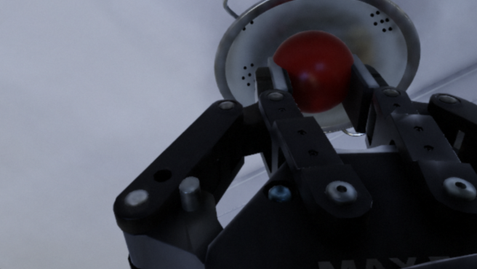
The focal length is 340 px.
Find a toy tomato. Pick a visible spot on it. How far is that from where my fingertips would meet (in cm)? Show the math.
Where the fingertips would meet: pixel (308, 75), depth ≈ 17.1 cm
Toy tomato: pixel (325, 76), depth ≈ 14.4 cm
Forward = object depth − fingertip depth = 14.4 − 17.1 = -2.7 cm
Right of the fingertips ≈ 0.3 cm
Down from the fingertips ≈ 0.3 cm
Total distance = √(forward² + right² + down²) = √((-2.7)² + 0.3² + 0.3²) = 2.7 cm
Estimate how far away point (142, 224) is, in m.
0.079
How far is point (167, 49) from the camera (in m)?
0.227
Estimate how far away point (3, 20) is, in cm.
19.9
